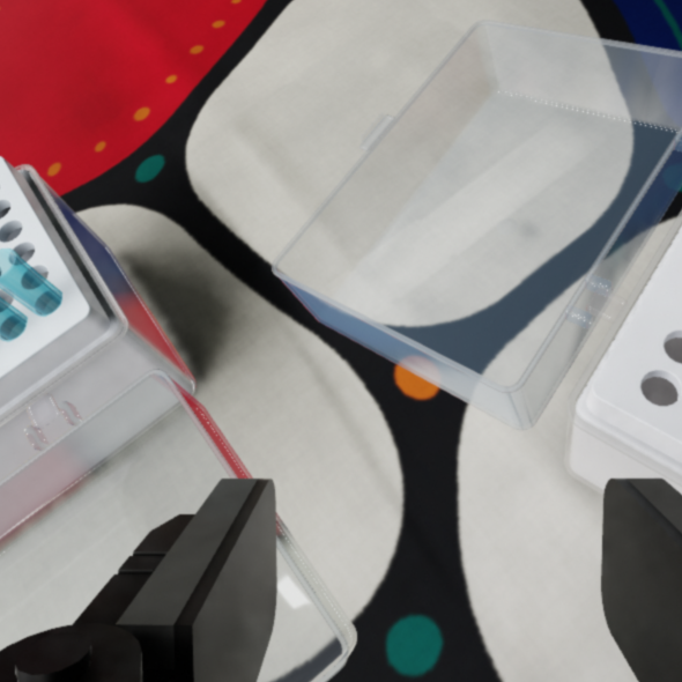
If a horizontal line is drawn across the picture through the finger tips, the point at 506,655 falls below it.
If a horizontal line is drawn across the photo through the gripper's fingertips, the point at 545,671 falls below it.
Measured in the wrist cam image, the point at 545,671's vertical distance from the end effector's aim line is 6 cm down.
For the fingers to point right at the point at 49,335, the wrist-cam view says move up.
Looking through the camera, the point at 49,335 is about 17 cm away.
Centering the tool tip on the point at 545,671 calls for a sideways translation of 3 cm right.
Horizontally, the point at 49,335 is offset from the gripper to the left.
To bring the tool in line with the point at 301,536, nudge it left.
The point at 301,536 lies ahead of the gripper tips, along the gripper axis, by 10 cm.
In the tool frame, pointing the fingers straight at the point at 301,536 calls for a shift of 3 cm left and 4 cm down.
